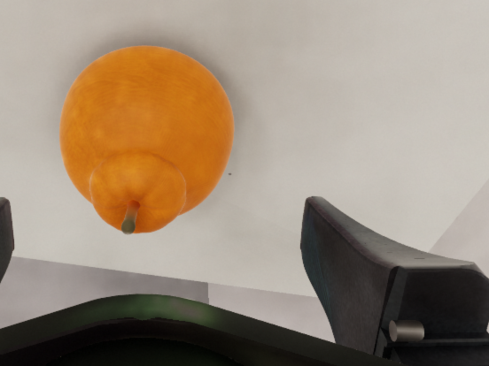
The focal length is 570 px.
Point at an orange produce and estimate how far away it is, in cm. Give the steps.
Position in the image: (141, 144)
Edges: (72, 182), (220, 84)
Span in the image = √((220 − 72)² + (182 − 84)²) = 178 px
Actual span ≈ 7.9 cm
Depth = focal length × actual span / span in the image = 570 × 7.9 / 178 = 25.3 cm
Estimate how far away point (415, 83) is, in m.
0.285
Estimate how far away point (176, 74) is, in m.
0.241
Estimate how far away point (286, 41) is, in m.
0.269
